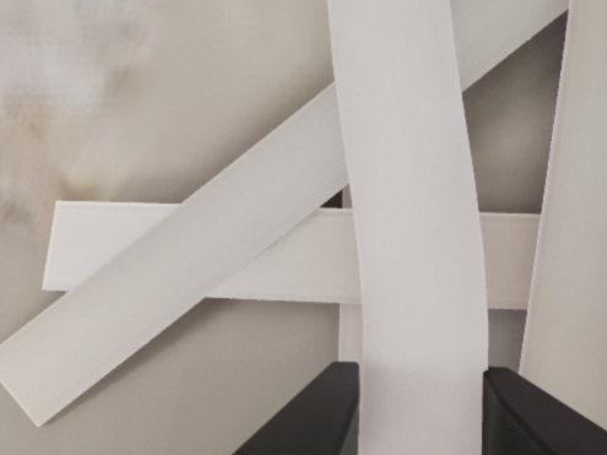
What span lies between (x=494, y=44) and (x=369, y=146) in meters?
0.06

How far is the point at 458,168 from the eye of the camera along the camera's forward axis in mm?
107

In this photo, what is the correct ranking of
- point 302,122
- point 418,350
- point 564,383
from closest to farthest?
point 418,350
point 564,383
point 302,122

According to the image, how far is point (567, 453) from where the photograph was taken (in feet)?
0.24

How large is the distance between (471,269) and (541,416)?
2.6cm

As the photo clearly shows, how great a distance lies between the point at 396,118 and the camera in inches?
4.30

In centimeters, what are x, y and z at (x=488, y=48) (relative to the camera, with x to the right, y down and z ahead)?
(3.8, -3.7, 15.0)

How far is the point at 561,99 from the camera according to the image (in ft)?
0.46

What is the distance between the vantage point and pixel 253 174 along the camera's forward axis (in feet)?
0.52

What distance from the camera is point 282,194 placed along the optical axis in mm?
155

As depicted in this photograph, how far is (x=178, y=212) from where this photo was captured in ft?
0.52

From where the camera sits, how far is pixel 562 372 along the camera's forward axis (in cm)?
13.4

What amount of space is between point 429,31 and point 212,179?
65 millimetres

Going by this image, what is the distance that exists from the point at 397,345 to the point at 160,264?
0.07m

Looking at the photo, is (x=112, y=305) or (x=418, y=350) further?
(x=112, y=305)

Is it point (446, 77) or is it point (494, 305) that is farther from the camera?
point (494, 305)

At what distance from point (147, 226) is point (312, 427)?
91 millimetres

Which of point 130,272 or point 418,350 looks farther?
point 130,272

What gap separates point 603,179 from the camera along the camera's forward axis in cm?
13.7

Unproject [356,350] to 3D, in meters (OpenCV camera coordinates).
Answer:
(0.011, 0.026, 0.152)

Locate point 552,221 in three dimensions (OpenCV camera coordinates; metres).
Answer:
(0.048, -0.001, 0.138)

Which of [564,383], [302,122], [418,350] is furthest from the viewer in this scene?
[302,122]
